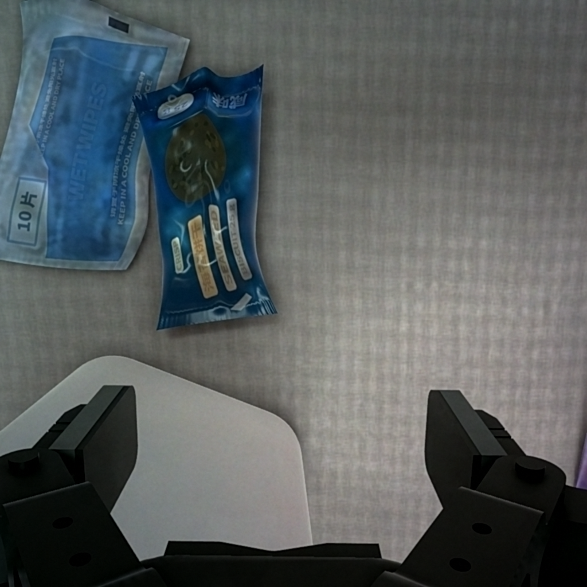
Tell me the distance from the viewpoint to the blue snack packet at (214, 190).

Roughly 27.2cm

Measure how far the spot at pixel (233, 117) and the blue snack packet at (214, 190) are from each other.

Roughly 3.3cm

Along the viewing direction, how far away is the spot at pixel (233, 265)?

Roughly 28.1cm

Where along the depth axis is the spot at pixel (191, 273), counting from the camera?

Roughly 27.9cm

